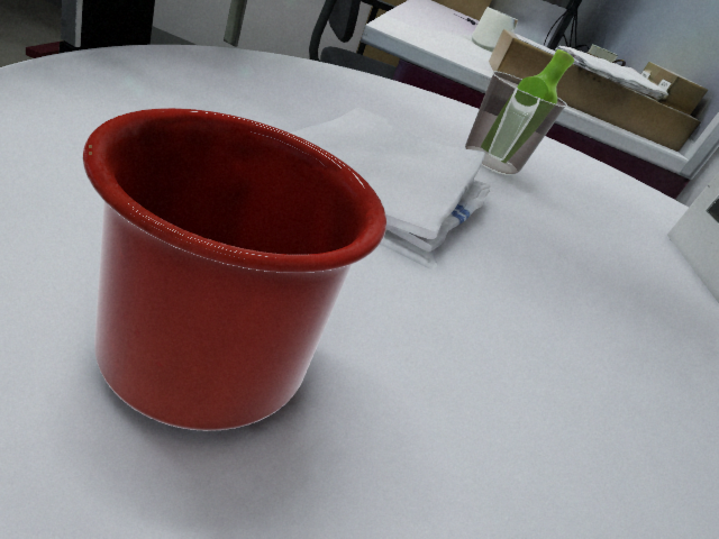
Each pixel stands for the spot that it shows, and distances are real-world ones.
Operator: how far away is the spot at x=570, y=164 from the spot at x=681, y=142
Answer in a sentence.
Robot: The real-world distance between the spot at x=681, y=142 and the spot at x=570, y=164 is approximately 23.7 inches.
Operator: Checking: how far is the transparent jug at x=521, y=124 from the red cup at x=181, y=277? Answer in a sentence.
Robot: The distance from the transparent jug at x=521, y=124 to the red cup at x=181, y=277 is 16.2 inches.
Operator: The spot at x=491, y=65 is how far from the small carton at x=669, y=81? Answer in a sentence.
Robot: Measured in 3D, the distance from the small carton at x=669, y=81 to the spot at x=491, y=65 is 14.8 inches.
